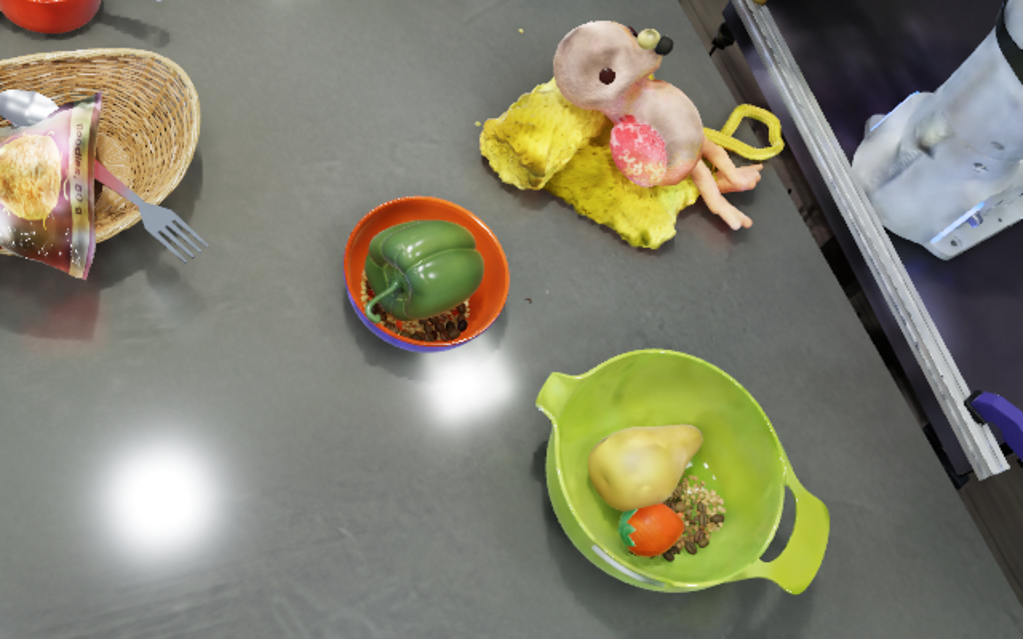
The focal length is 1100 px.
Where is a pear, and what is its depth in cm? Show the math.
Position in the image: (633, 452)
Endpoints: (588, 470), (687, 466)
Size in the image = sqrt((687 - 588)^2 + (470 - 466)^2) = 99 px
Actual size: about 7.8 cm
Distance from the camera = focal length * actual size / size in the image = 1100 * 7.8 / 99 = 86.7 cm
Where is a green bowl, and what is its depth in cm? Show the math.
Position in the image: (675, 396)
Endpoints: (546, 469), (794, 472)
Size in the image = sqrt((794 - 546)^2 + (472 - 469)^2) = 248 px
Actual size: about 19.7 cm
Distance from the camera = focal length * actual size / size in the image = 1100 * 19.7 / 248 = 87.4 cm
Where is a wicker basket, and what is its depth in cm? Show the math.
Position in the image: (106, 144)
Endpoints: (55, 52), (193, 157)
Size in the image = sqrt((193 - 55)^2 + (157 - 52)^2) = 173 px
Actual size: about 14.0 cm
Distance from the camera = focal length * actual size / size in the image = 1100 * 14.0 / 173 = 89.0 cm
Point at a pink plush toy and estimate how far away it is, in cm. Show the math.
Position in the image: (664, 127)
Endpoints: (584, 24), (739, 228)
Size in the image = sqrt((739 - 584)^2 + (228 - 24)^2) = 256 px
Actual size: about 23.9 cm
Distance from the camera = focal length * actual size / size in the image = 1100 * 23.9 / 256 = 102.7 cm
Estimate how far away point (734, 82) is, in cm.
239.4
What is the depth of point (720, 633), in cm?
87.3
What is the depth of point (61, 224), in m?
0.782
